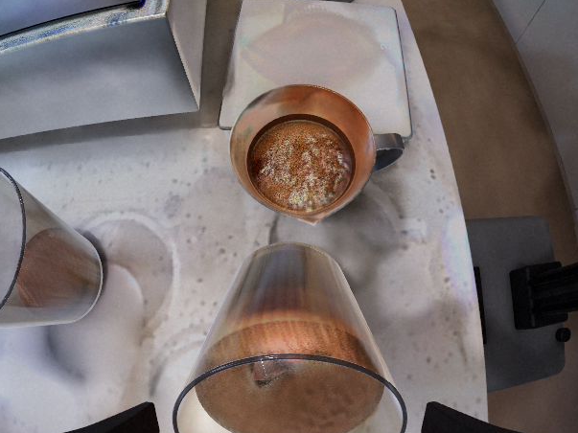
Seen from my wrist camera, is the coffee glass located at x=286, y=379 above or below my line, and how far in centimeters?
0.7 cm up
how far the small steel espresso pitcher located at x=290, y=149 from gripper fingers
Use centimeters.
14.3 cm
Compute the distance from the fingertips to the spot at pixel x=290, y=155. Use centimeters.
14.0 cm
